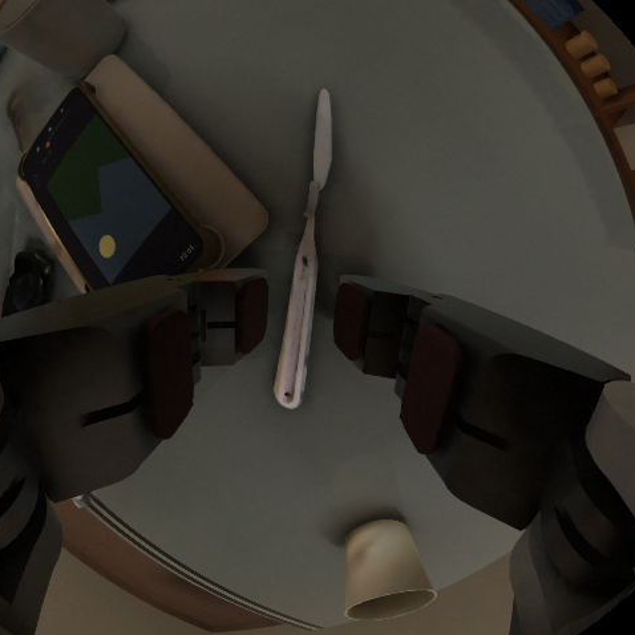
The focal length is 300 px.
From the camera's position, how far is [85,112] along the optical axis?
0.110m

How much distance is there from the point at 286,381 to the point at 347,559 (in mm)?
170

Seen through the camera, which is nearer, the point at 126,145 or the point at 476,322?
the point at 476,322

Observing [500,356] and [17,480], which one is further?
[500,356]

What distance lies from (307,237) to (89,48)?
7.95 inches

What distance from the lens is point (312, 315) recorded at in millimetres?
166

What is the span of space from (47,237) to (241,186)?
144 millimetres

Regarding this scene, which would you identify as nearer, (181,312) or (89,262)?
(181,312)

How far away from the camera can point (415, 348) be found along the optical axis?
7.6 centimetres

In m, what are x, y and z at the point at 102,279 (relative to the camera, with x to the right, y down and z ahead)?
(-0.118, -0.021, 0.136)

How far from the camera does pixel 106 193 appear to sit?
0.125m

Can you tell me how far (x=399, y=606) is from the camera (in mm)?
167

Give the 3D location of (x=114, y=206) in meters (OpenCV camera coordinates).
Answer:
(-0.106, -0.060, 0.127)

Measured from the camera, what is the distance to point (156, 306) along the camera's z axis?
6.0 cm

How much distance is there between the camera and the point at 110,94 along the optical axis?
119 mm

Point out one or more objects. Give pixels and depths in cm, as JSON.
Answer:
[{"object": "cream cup", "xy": [372, 557], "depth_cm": 17.8}, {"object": "white utensil", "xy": [300, 298], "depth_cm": 16.4}, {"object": "phone", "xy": [100, 235], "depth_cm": 13.0}]

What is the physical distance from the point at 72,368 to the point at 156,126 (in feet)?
0.508

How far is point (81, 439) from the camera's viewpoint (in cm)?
4.1
